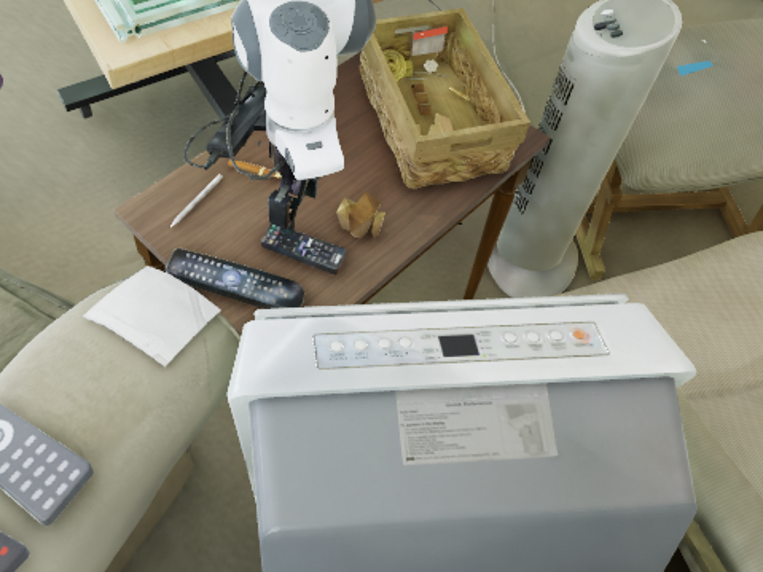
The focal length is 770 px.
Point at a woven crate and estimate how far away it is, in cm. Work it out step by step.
Pixel: (454, 160)
Endpoints: (380, 121), (499, 70)
Size in pixels = sqrt((499 - 380)**2 + (121 - 70)**2) = 129 px
Real size ~ 21.7 cm
Distance from the camera = focal length * real size / size in pixels = 770 * 21.7 / 129 = 129.5 cm
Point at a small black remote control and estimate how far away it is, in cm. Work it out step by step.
Pixel: (320, 254)
Endpoints: (264, 233), (342, 262)
Size in pixels = sqrt((342 - 264)**2 + (262 - 233)**2) = 83 px
Real size ~ 13.2 cm
Distance from the camera = focal length * real size / size in pixels = 770 * 13.2 / 83 = 122.5 cm
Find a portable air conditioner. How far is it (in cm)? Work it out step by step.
Pixel: (478, 467)
Endpoints: (259, 538), (695, 498)
Size in pixels = sqrt((695 - 259)**2 + (538 - 498)**2) = 438 px
Real size ~ 43.9 cm
Distance from the camera = focal length * real size / size in pixels = 770 * 43.9 / 438 = 77.2 cm
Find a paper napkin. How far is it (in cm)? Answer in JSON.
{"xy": [174, 317], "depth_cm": 98.5}
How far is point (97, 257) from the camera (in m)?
1.901
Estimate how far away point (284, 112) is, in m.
0.936
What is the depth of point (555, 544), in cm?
80.5
